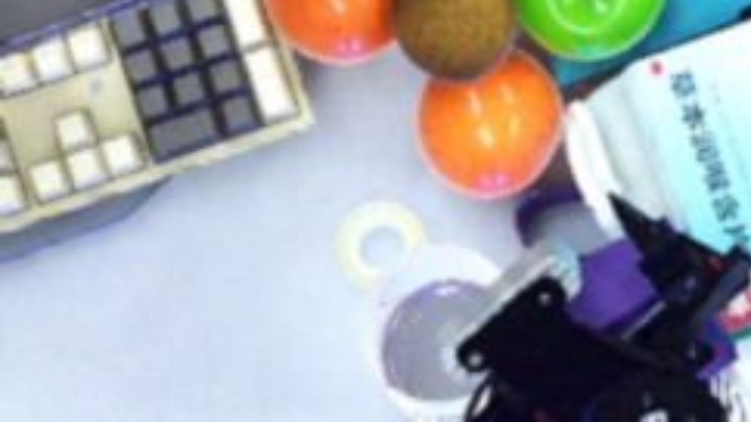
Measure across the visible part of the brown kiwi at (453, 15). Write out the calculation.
True span ≈ 6.3 cm
Edge pixels: (391, 15), (518, 15)
Span in the image = 518 - 391 = 127 px
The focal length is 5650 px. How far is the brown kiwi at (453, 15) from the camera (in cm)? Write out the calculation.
Distance = focal length · true span / span in the image = 5650 · 6.3 / 127 = 280.3 cm
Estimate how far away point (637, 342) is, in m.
2.621
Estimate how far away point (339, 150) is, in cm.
288.6
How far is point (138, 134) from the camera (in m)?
2.846
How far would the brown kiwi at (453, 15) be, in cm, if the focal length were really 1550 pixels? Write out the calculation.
Distance = focal length · true span / span in the image = 1550 · 6.3 / 127 = 76.9 cm
